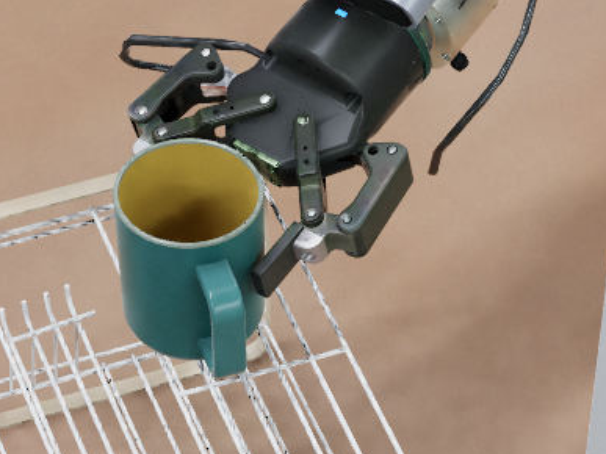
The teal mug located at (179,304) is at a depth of 189 cm.
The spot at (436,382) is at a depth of 213 cm.
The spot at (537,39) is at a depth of 234 cm.
